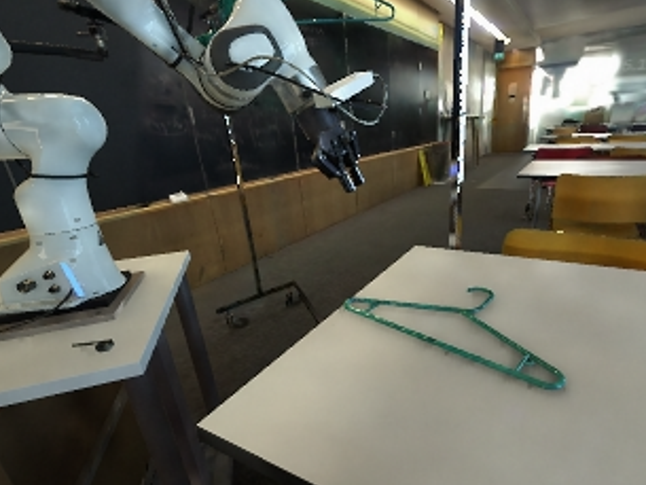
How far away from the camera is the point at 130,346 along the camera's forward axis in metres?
0.666

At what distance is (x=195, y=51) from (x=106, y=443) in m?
0.937

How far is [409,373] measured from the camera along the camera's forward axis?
0.494 meters

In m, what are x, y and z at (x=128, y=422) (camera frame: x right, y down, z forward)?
(-0.544, 0.540, 1.120)

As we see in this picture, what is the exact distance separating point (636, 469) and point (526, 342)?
0.760 feet

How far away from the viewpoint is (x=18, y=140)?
73.8 centimetres

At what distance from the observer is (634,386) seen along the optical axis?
0.396 m

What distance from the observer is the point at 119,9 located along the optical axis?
0.599 m

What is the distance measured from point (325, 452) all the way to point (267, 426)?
8.7cm

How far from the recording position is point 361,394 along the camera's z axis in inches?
18.49

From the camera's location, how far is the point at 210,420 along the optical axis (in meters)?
0.473

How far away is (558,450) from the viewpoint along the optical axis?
1.101ft

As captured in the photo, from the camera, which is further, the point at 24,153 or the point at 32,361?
the point at 24,153

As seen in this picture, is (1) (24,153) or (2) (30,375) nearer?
(2) (30,375)

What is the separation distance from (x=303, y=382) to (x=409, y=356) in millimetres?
166

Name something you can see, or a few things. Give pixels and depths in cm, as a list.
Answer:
- clothes rack [460, 106]: 84.7 cm

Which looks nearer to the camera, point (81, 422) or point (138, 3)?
point (138, 3)

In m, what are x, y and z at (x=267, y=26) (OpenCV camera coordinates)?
(-0.071, -0.337, 0.610)
